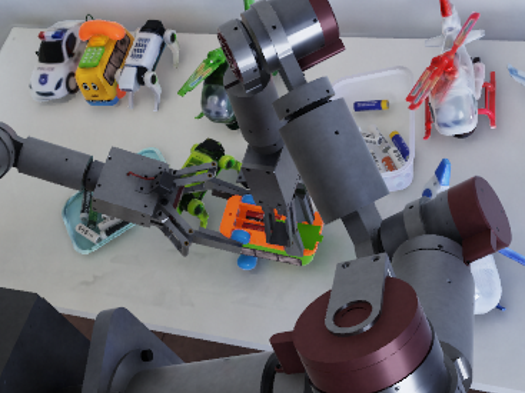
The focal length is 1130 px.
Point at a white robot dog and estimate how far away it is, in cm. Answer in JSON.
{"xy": [148, 55], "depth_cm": 174.1}
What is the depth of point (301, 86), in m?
1.092
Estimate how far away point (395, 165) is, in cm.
152.3
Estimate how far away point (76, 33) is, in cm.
186.2
